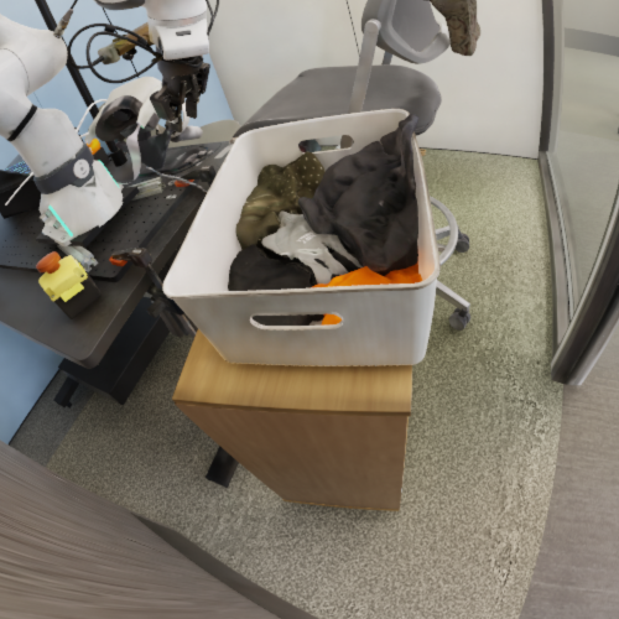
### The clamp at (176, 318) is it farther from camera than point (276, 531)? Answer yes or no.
no

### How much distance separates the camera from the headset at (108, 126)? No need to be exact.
73 cm

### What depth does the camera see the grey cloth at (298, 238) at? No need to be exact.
56 cm

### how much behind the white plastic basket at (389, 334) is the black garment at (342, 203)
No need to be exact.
14 cm

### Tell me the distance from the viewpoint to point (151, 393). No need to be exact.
135 cm

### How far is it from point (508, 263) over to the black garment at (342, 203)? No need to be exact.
113 cm

